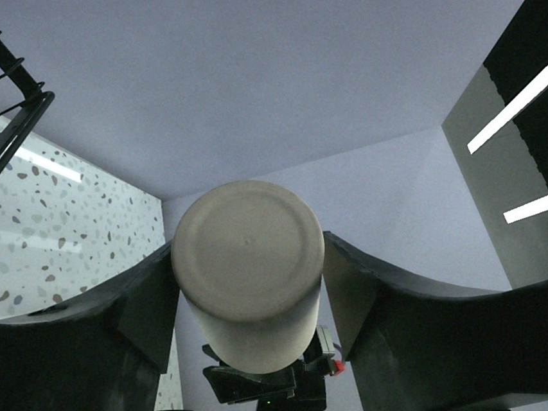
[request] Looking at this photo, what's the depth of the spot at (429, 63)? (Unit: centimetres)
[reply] 65.5 cm.
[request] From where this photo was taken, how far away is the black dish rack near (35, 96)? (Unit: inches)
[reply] 10.2 in.
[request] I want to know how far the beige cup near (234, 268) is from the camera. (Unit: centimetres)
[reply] 11.3 cm.
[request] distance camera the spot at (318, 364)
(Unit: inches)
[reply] 16.3 in.
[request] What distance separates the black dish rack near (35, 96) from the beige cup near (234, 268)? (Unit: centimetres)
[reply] 27.2 cm.
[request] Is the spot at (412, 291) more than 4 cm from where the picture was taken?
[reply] Yes.
